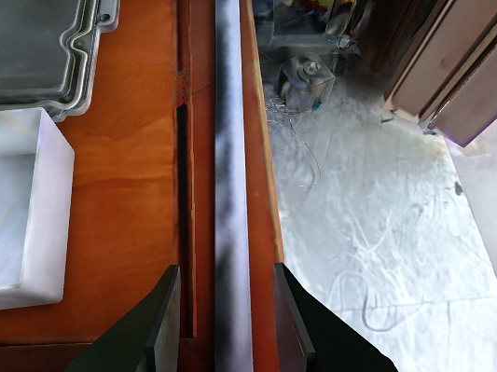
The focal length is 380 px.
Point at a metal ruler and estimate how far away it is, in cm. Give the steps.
Location: (238, 285)
Endpoints: (214, 186), (246, 186)
Size in the image = 246 - 214 = 32 px
Real size ~ 2.0 cm
Distance = focal length * real size / size in the image = 380 * 2.0 / 32 = 23.8 cm
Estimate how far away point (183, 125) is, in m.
0.278
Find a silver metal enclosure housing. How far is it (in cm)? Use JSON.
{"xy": [105, 18], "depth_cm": 28.8}
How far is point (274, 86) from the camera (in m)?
0.817
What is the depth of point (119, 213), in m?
0.249
